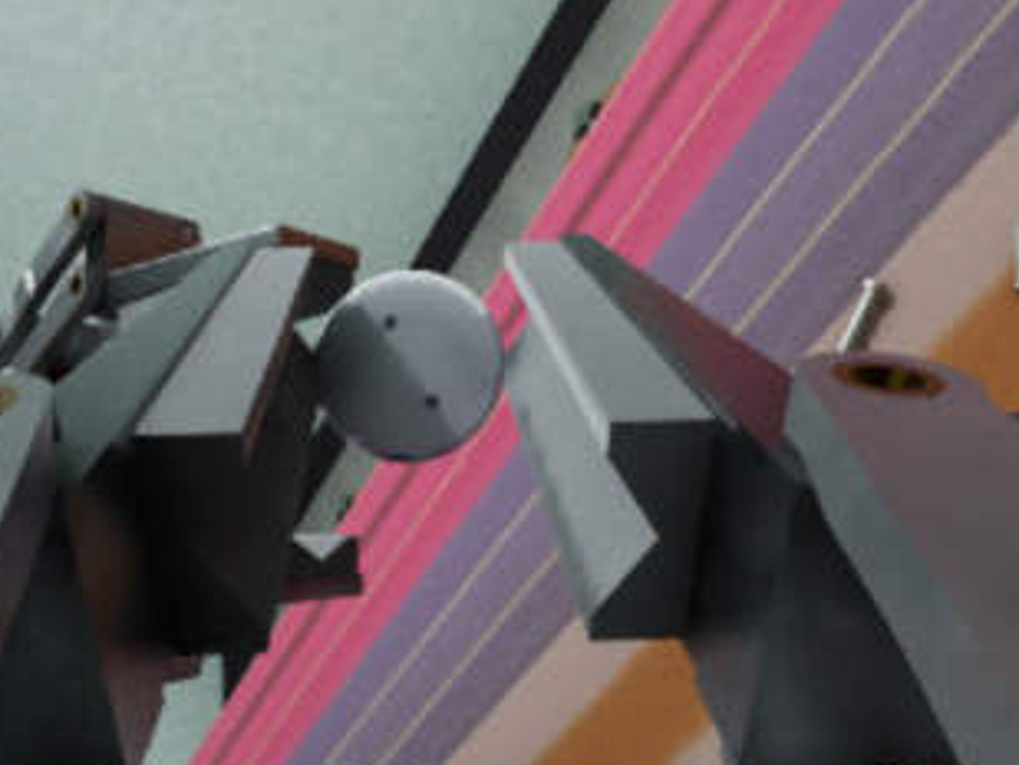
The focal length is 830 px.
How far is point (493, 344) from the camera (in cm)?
11.6
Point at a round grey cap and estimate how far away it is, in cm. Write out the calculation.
Pixel: (436, 387)
Edges: (408, 270), (408, 464)
Apparent span = 464 - 270 = 194 px
True span ~ 2.7 cm
Distance from the camera = focal length * true span / apparent span = 830 * 2.7 / 194 = 11.6 cm
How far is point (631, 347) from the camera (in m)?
0.07
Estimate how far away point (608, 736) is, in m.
0.37
